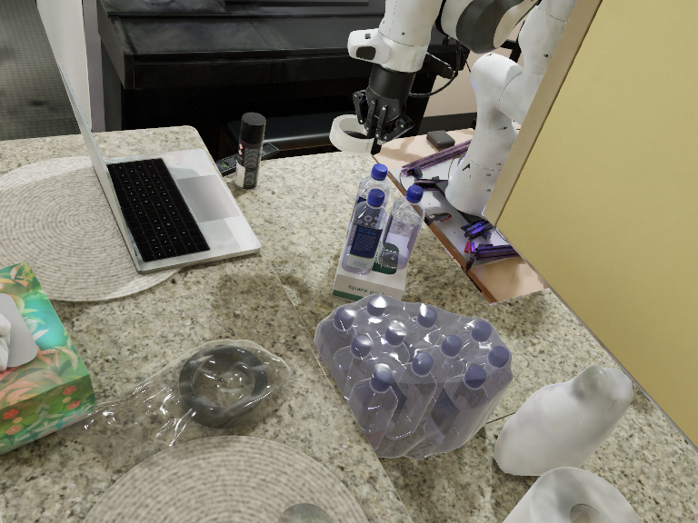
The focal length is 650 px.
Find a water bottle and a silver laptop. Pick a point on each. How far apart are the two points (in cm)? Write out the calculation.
Water bottle: at (372, 234), depth ≈ 118.0 cm
Silver laptop: at (192, 222), depth ≈ 116.9 cm
Gap in the image plane ≈ 32.7 cm
Depth gap = 118.0 - 116.9 = 1.1 cm
Distance = √(gap in the image plane² + depth gap²) = √(32.7² + 1.1²) = 32.7 cm
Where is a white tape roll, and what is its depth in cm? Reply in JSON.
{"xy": [344, 139], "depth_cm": 118.9}
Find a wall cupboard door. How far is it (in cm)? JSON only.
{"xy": [539, 109], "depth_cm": 50.0}
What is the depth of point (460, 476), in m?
1.055
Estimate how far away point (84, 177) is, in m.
1.209
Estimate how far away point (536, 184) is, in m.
0.517
